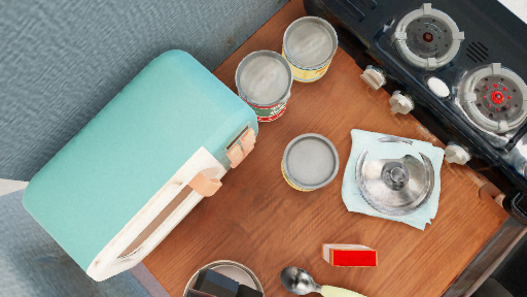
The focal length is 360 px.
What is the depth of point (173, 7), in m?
0.336
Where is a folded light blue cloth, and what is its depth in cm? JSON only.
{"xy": [351, 193], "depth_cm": 46.6}
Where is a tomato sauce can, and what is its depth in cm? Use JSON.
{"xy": [261, 90], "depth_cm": 41.8}
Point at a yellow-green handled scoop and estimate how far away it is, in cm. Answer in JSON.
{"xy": [297, 279], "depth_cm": 44.1}
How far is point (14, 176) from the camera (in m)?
0.341
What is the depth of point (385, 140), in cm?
46.7
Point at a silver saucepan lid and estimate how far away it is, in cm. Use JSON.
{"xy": [409, 189], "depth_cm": 45.7}
